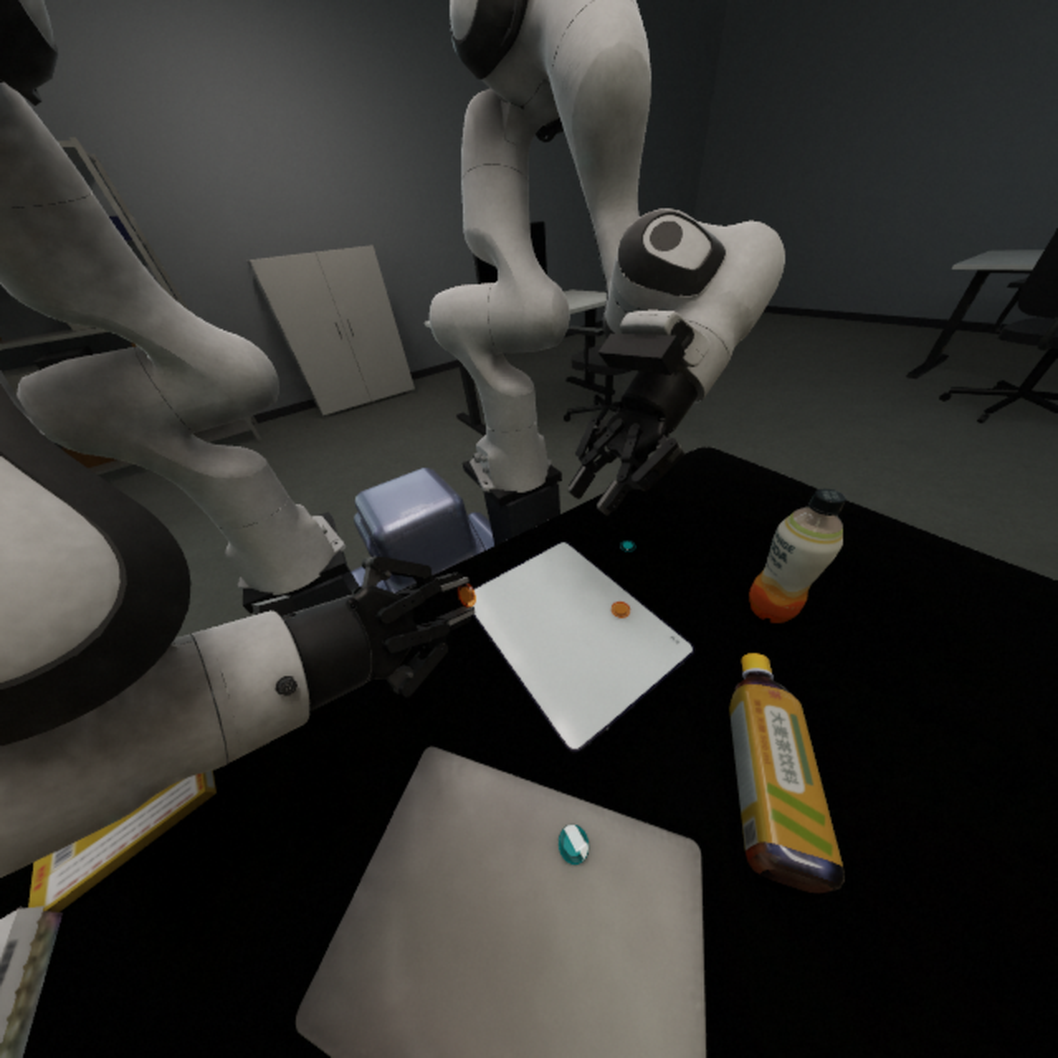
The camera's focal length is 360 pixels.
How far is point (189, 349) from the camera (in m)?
0.430
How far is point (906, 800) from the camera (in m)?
0.360
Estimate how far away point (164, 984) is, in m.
0.312
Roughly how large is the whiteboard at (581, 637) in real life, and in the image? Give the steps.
Real span ≈ 29.2 cm
Edges: (520, 563), (635, 704)
Span in the image = √((635 - 520)² + (704 - 563)²) = 182 px
